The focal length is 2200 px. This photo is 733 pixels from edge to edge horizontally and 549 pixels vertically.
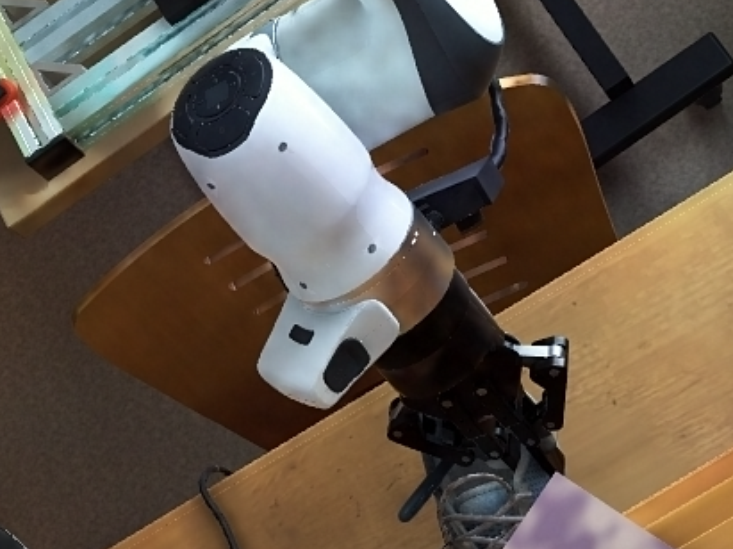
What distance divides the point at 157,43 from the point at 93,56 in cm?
7.8

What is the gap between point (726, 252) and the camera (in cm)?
155.5

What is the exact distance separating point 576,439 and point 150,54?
1.561 feet

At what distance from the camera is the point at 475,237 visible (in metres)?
1.757

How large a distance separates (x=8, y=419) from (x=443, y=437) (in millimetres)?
1285

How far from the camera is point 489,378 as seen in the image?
1.340 metres

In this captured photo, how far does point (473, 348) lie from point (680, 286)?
11.82 inches

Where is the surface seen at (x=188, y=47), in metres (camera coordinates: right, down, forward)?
(-0.139, -0.178, 1.731)

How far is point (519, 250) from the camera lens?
177.1 cm

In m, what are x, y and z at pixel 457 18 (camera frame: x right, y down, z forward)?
(0.052, -0.145, 1.251)

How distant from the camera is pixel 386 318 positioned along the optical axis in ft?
4.144

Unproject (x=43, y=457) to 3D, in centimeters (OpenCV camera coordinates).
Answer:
(-37.2, 21.1, 255.8)

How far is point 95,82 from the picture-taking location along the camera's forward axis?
1748mm

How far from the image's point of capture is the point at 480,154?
166.7 centimetres

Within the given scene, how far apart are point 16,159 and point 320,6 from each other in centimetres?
57.3

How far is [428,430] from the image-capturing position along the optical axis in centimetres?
139.6

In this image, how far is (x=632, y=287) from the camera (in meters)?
1.573
